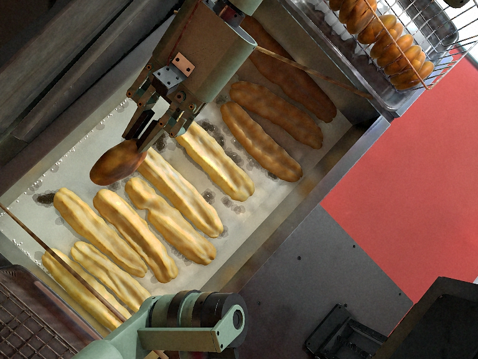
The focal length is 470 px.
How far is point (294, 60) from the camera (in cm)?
120.9
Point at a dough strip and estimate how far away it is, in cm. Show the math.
Pixel: (120, 286)
Edges: (102, 282), (116, 265)
Apparent size = √((116 − 102)² + (282 − 265)²) = 22 px
Actual size ≈ 4.8 cm
Depth = focal length × actual size ÷ apparent size = 470 × 4.8 ÷ 22 = 102.5 cm
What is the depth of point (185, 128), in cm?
62.6
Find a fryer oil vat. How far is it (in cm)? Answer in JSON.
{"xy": [284, 219], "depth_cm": 104.0}
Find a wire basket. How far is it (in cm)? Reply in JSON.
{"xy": [451, 67], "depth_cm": 96.9}
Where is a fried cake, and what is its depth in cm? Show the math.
Pixel: (119, 157)
Edges: (93, 182), (137, 147)
Apparent size = √((137 − 93)² + (182 − 147)²) = 56 px
Actual size ≈ 7.9 cm
Depth = focal length × actual size ÷ apparent size = 470 × 7.9 ÷ 56 = 66.3 cm
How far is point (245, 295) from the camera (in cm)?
143.1
